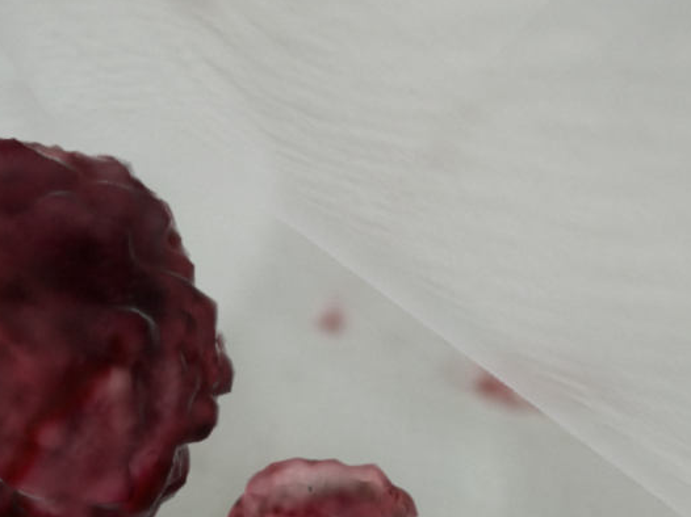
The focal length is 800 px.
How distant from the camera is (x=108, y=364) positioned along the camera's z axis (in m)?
0.10

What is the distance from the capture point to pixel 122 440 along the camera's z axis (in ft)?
0.35

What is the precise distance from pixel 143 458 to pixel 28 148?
0.05 metres

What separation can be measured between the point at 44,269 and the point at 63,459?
0.084 ft

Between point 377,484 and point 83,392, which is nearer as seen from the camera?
point 83,392

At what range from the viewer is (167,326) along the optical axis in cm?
11.2

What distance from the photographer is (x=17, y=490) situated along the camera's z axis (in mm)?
102

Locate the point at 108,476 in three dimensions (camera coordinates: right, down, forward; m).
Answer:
(-0.032, 0.029, 0.105)

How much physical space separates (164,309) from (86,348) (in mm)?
14

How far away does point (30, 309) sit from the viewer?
4.03 inches

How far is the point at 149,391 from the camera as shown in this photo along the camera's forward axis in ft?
0.36

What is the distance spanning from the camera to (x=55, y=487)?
0.10m

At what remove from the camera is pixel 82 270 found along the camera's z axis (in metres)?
0.11

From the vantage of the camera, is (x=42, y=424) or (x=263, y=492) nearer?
(x=42, y=424)

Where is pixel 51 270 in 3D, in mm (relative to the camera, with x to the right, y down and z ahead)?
(-39, 2, 104)

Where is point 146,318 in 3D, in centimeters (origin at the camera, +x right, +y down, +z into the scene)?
(-2.8, 0.8, 10.9)

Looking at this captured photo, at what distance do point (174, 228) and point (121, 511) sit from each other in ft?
0.14

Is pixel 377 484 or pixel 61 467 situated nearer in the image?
pixel 61 467

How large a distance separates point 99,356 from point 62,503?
0.068 ft

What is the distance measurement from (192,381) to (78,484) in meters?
0.02

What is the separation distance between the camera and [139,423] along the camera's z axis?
0.349ft
